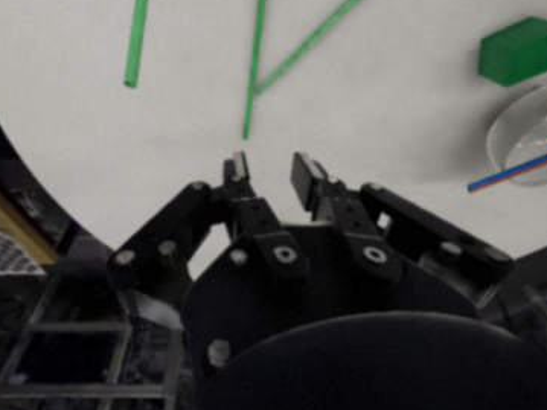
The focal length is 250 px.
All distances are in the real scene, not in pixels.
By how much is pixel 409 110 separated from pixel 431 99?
30 millimetres

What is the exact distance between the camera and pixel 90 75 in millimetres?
297

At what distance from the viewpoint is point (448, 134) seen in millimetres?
462

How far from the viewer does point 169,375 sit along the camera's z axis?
1152 mm

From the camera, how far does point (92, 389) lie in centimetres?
108.2

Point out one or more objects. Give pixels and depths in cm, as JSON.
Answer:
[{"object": "green cube", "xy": [518, 49], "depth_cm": 32.3}, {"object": "green straw", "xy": [258, 32], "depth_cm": 29.4}]

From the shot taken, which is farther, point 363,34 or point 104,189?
point 104,189

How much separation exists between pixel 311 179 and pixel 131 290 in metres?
0.098

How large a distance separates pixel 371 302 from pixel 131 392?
4.747 feet

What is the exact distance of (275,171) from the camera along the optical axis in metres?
0.470

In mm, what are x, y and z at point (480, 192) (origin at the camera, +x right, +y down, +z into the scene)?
(389, -31, 580)

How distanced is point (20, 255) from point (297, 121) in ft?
2.492

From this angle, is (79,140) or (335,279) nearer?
(335,279)

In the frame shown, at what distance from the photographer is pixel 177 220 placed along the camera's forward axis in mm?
93

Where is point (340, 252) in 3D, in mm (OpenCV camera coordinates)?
(21, 15, 93)

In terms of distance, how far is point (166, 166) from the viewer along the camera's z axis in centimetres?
42.8

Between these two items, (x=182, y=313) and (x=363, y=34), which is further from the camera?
(x=363, y=34)

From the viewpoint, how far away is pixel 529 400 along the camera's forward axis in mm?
39
